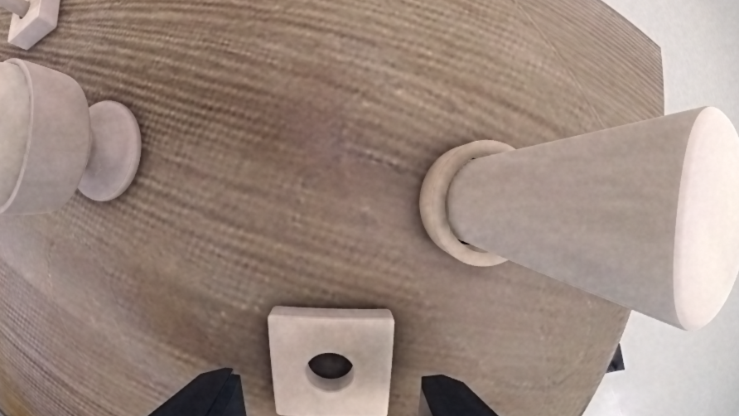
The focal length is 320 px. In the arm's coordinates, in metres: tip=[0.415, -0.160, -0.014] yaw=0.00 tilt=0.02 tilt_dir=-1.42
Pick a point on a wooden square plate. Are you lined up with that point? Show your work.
Wooden square plate: at (368, 389)
Where the gripper would land: (332, 358)
Offset right in the picture ≈ 0.013 m
Offset up in the picture ≈ -0.007 m
Picture right, in the arm's axes = (cos(yaw), sin(yaw)) = (cos(0.00), sin(0.00)) = (1.000, 0.000)
Picture up, in the arm's axes = (-sin(yaw), cos(yaw)) = (0.000, 1.000)
Move = offset right × picture right + offset up × picture up = 0.013 × (1.000, 0.000) + (-0.007) × (0.000, 1.000) = (0.013, -0.007) m
Goal = tip + move = (0.415, -0.160) + (0.013, -0.007) = (0.428, -0.167) m
Length of the move = √(0.013² + (-0.007)²) = 0.015 m
Lined up (within 0.02 m)? 0.015 < 0.02, so yes
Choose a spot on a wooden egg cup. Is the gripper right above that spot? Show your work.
Wooden egg cup: at (107, 144)
Where the gripper would land: (332, 358)
Offset right in the picture ≈ -0.087 m
Offset up in the picture ≈ 0.083 m
Picture right, in the arm's axes = (cos(yaw), sin(yaw)) = (cos(0.00), sin(0.00)) = (1.000, 0.000)
Picture up, in the arm's axes = (-sin(yaw), cos(yaw)) = (0.000, 1.000)
Move = offset right × picture right + offset up × picture up = -0.087 × (1.000, 0.000) + 0.083 × (0.000, 1.000) = (-0.087, 0.083) m
Goal = tip + move = (0.415, -0.160) + (-0.087, 0.083) = (0.328, -0.077) m
Length of the move = √((-0.087)² + 0.083²) = 0.120 m
Lined up (within 0.02 m)? 0.120 ≥ 0.02, so no
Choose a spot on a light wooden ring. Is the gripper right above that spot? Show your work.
Light wooden ring: at (440, 184)
Where the gripper would land: (332, 358)
Offset right in the picture ≈ 0.033 m
Offset up in the picture ≈ 0.067 m
Picture right, in the arm's axes = (cos(yaw), sin(yaw)) = (cos(0.00), sin(0.00)) = (1.000, 0.000)
Picture up, in the arm's axes = (-sin(yaw), cos(yaw)) = (0.000, 1.000)
Move = offset right × picture right + offset up × picture up = 0.033 × (1.000, 0.000) + 0.067 × (0.000, 1.000) = (0.033, 0.067) m
Goal = tip + move = (0.415, -0.160) + (0.033, 0.067) = (0.448, -0.093) m
Length of the move = √(0.033² + 0.067²) = 0.075 m
Lined up (within 0.02 m)? 0.075 ≥ 0.02, so no
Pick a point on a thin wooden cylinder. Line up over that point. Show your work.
Thin wooden cylinder: at (25, 10)
Where the gripper would land: (332, 358)
Offset right in the picture ≈ -0.165 m
Offset up in the picture ≈ 0.160 m
Picture right, in the arm's axes = (cos(yaw), sin(yaw)) = (cos(0.00), sin(0.00)) = (1.000, 0.000)
Picture up, in the arm's axes = (-sin(yaw), cos(yaw)) = (0.000, 1.000)
Move = offset right × picture right + offset up × picture up = -0.165 × (1.000, 0.000) + 0.160 × (0.000, 1.000) = (-0.165, 0.160) m
Goal = tip + move = (0.415, -0.160) + (-0.165, 0.160) = (0.250, 0.000) m
Length of the move = √((-0.165)² + 0.160²) = 0.230 m
Already lined up (within 0.02 m)? 0.230 ≥ 0.02, so no
